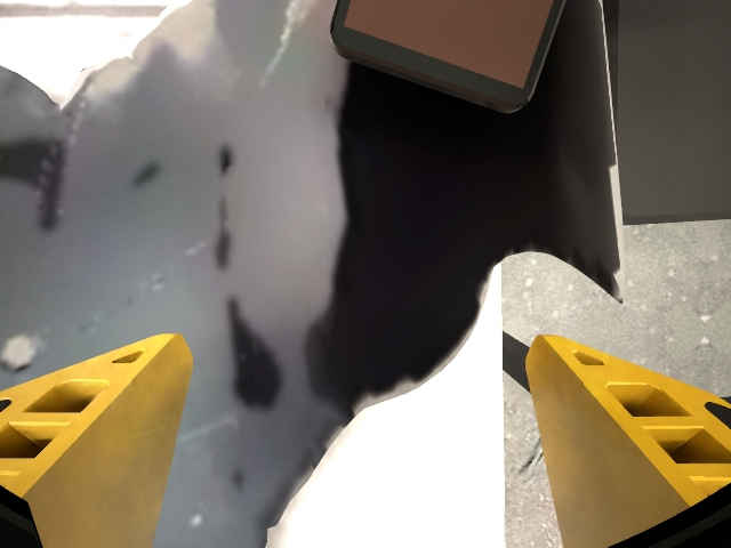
Q1. Is the spot at pixel <79, 538> or the spot at pixel <643, 51> the nearer one?
A1. The spot at pixel <79, 538>.

Q2. So how far away from us is the spot at pixel <680, 62> in this picture (millimeters)? Write numbers in words.
A2. Five hundred forty millimetres.

Q3. What's the distance from my viewpoint to the spot at pixel <27, 332> (millimeters)? Write numbers in words.
A3. Two hundred thirteen millimetres.

